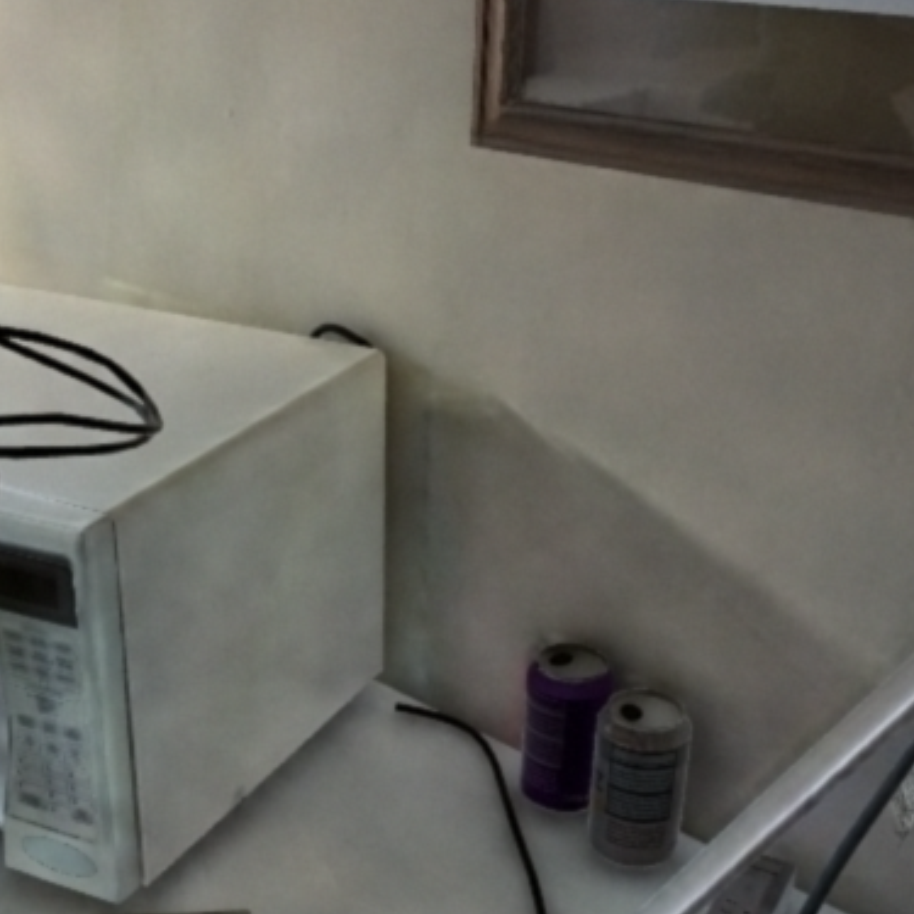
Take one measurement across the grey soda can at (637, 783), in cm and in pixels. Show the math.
True size ≈ 13.0 cm
Edges: (627, 867), (649, 689)
Apparent size = √((649 - 627)² + (867 - 689)²) = 179 px
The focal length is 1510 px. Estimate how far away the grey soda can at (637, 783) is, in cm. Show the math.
Distance = focal length · true size / apparent size = 1510 · 13.0 / 179 = 109.7 cm
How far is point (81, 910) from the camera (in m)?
1.087
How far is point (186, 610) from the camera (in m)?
1.039
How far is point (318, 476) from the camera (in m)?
1.154
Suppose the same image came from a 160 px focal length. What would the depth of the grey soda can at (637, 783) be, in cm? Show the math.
Distance = focal length · true size / apparent size = 160 · 13.0 / 179 = 11.6 cm
